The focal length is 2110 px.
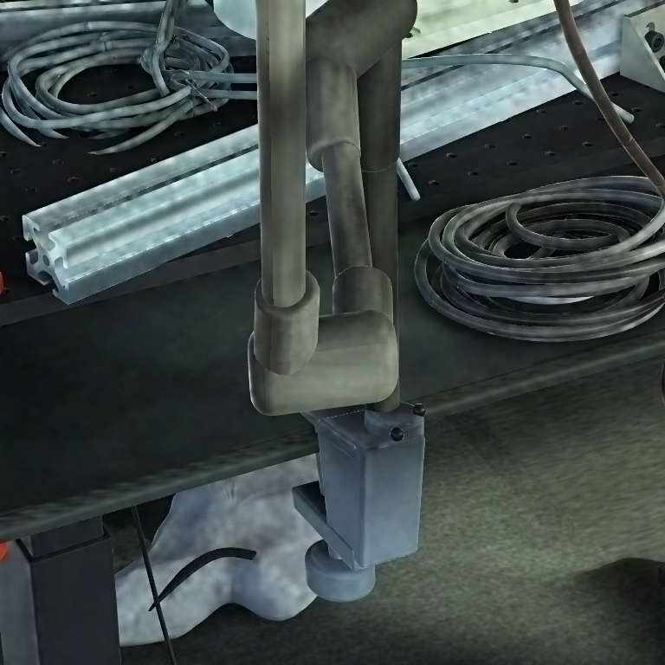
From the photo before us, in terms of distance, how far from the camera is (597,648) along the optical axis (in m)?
2.105

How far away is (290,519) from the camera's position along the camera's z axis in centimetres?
215.5

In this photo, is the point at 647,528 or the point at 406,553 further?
the point at 647,528

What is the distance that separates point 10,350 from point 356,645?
1.108m

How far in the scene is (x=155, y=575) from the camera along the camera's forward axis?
6.829ft

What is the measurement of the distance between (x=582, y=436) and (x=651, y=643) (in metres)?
0.362

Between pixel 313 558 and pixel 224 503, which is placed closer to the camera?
pixel 313 558

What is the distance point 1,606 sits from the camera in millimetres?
1406

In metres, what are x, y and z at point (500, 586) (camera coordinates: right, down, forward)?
(0.174, 0.264, 2.189)

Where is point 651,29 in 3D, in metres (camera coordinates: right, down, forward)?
(0.197, -0.187, 1.302)

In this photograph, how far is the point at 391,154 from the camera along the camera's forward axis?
0.900 m

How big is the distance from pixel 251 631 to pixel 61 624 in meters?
0.811

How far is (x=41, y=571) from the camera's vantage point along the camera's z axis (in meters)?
1.309

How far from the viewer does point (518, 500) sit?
231.4 cm

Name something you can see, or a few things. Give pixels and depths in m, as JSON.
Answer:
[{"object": "coiled cable", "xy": [532, 222], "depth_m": 1.150}, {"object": "grey cable", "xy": [134, 46], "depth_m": 1.309}]

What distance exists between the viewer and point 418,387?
1030 millimetres

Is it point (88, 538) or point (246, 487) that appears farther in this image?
point (246, 487)

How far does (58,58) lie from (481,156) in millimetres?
276
